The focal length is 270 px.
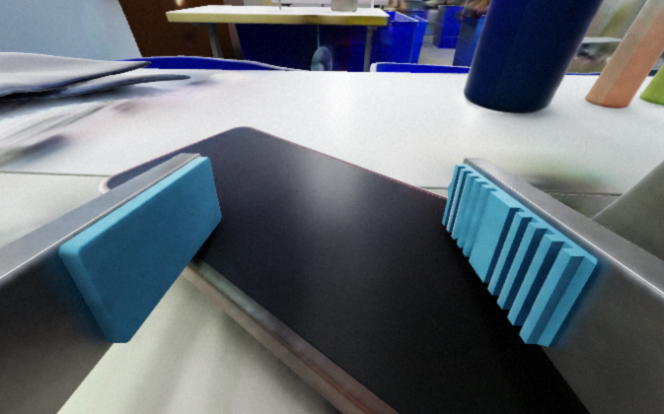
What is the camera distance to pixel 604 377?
3.8cm

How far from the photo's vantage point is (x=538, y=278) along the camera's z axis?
0.047 meters

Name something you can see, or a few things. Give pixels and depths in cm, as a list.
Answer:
- orange thread spool (616,90): 22.1 cm
- dark blue bottle (566,4): 16.9 cm

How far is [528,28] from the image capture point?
18.1 cm

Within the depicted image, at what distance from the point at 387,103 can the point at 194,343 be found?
0.718 feet

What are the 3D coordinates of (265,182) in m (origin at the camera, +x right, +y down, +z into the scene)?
(-0.026, -0.010, 0.108)

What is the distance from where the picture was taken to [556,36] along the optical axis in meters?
0.179

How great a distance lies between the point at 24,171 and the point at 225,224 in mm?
142

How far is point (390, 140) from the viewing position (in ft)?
0.582

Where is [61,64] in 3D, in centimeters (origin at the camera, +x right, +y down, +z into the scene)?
(-26.2, -13.8, 26.5)

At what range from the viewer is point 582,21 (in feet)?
0.576

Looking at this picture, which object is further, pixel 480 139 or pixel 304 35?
pixel 304 35

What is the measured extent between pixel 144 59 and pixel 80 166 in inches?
25.48

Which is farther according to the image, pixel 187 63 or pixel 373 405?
pixel 187 63

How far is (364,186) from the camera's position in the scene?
0.107m

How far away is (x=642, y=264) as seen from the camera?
0.119 ft

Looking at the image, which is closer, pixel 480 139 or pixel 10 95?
pixel 480 139

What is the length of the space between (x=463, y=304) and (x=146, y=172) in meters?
0.084
